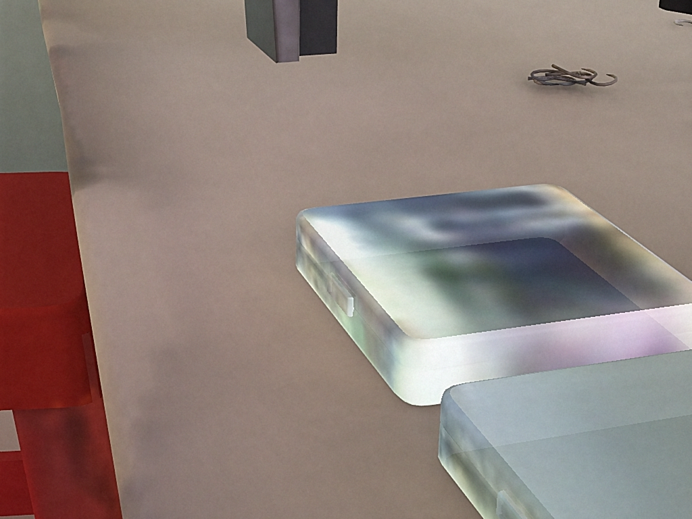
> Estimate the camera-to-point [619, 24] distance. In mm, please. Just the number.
571
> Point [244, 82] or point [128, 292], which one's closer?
point [128, 292]
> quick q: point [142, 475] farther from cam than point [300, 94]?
no
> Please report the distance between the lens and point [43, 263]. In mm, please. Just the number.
1069
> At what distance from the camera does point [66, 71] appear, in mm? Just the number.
496
